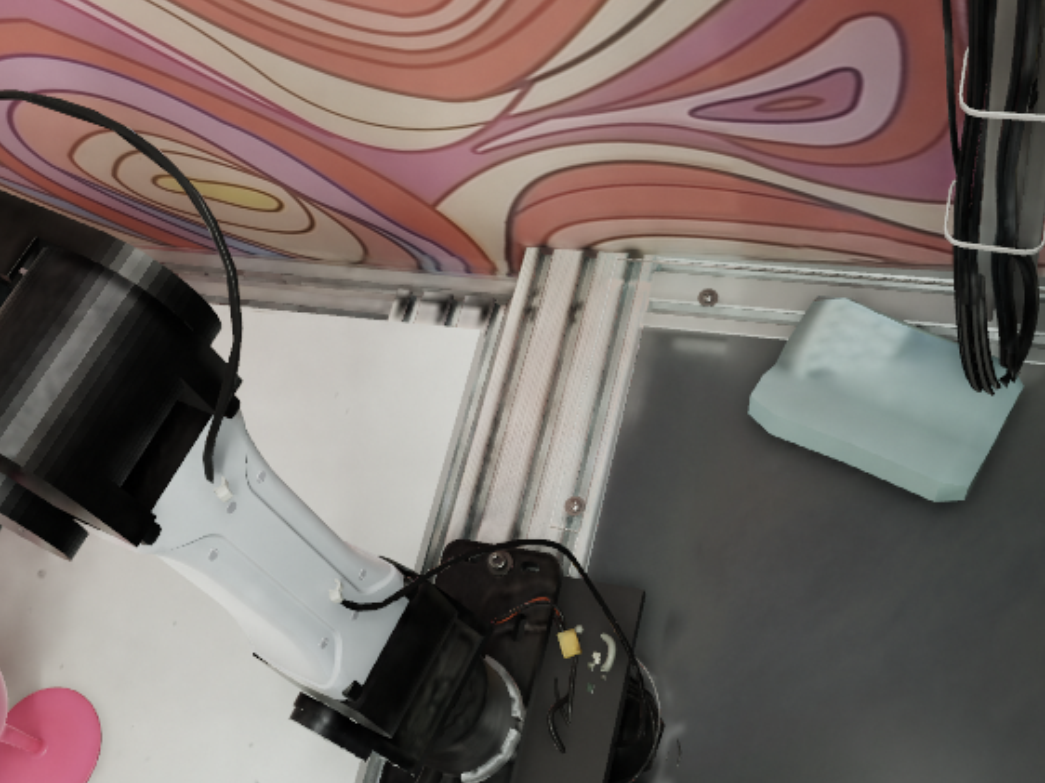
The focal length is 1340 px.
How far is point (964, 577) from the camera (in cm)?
70.2
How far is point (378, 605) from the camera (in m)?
0.582
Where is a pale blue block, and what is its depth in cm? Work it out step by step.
Pixel: (845, 378)
Edge pixels: (781, 353), (994, 442)
Span in the image = √((994 − 781)² + (442 − 353)²) = 231 px
Real span ≈ 12.4 cm
Distance = focal length × real span ÷ span in the image = 1340 × 12.4 ÷ 231 = 71.9 cm
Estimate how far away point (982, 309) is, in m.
0.732
